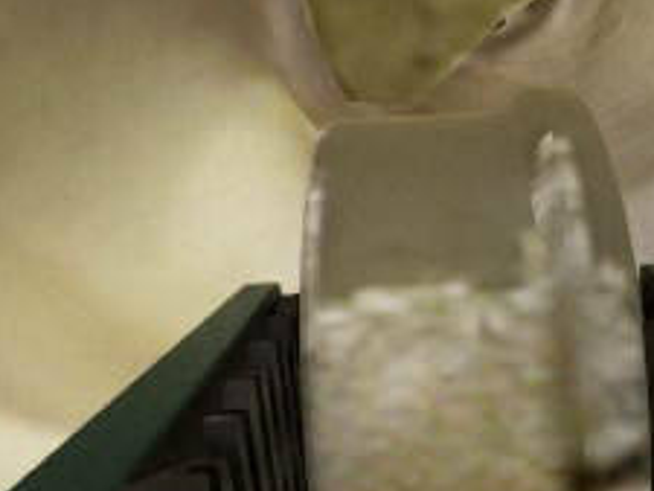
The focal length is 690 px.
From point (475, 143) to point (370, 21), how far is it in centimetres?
8.1

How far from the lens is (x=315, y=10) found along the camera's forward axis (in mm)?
154

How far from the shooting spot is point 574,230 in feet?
0.214

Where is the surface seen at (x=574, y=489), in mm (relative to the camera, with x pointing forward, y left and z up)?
(60, -23, -23)

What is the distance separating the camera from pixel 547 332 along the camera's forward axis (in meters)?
0.064

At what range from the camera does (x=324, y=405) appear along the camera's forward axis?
0.216 ft

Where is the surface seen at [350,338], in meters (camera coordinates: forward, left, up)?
(0.067, -0.003, -0.009)

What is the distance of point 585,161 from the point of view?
0.230 ft

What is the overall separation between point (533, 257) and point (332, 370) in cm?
2.3

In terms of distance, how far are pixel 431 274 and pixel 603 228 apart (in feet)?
0.057

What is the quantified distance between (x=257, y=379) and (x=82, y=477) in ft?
0.056

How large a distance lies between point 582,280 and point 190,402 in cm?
3.7

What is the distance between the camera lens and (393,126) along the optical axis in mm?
89

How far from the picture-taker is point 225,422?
4.7 centimetres

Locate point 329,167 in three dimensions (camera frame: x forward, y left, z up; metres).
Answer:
(0.081, -0.001, 0.008)

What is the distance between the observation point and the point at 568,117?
77mm

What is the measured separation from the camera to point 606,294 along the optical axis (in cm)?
6.1

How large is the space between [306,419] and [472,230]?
0.99 inches
